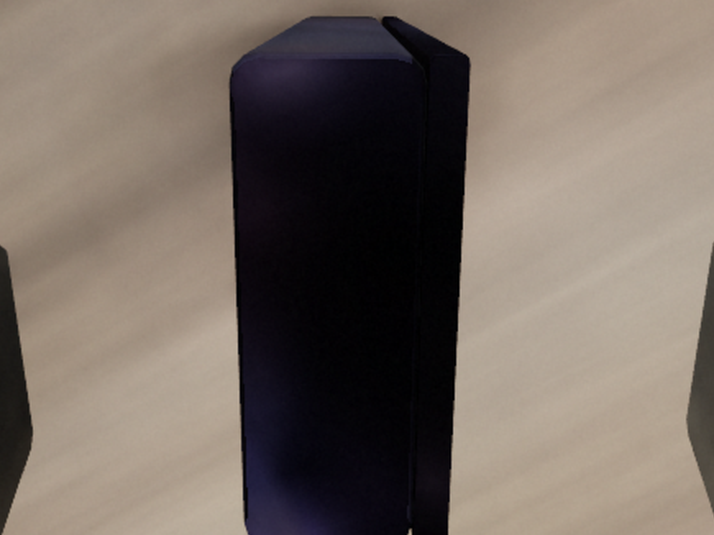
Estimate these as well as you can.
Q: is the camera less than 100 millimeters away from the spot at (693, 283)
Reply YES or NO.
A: NO.
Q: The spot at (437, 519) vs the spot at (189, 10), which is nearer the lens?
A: The spot at (437, 519).
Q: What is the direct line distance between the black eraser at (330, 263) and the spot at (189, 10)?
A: Roughly 144 millimeters.
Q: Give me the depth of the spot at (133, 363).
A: Roughly 243 millimeters.
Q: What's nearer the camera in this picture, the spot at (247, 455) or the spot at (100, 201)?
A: The spot at (247, 455).
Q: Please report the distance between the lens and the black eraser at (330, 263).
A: Roughly 91 millimeters.
